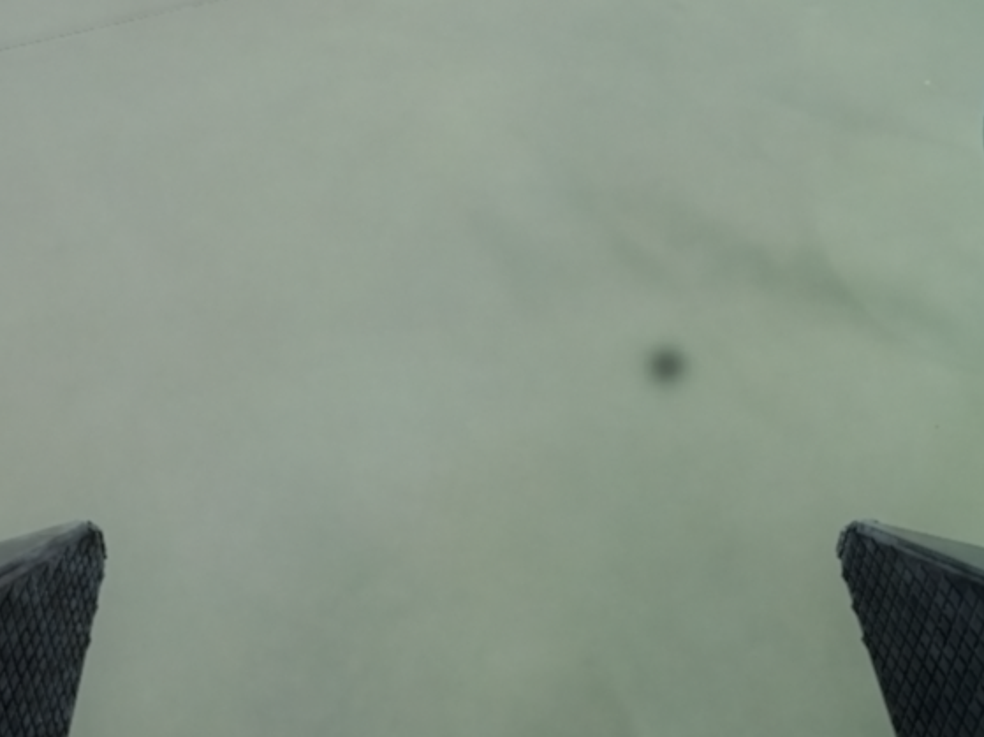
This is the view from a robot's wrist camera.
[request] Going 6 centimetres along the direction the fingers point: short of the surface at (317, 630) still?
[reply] No
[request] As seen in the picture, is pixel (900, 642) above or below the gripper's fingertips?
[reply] Below
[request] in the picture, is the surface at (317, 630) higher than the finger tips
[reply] No
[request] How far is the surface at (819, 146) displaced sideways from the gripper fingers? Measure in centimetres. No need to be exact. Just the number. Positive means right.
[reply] 9
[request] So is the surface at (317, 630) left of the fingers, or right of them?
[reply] left
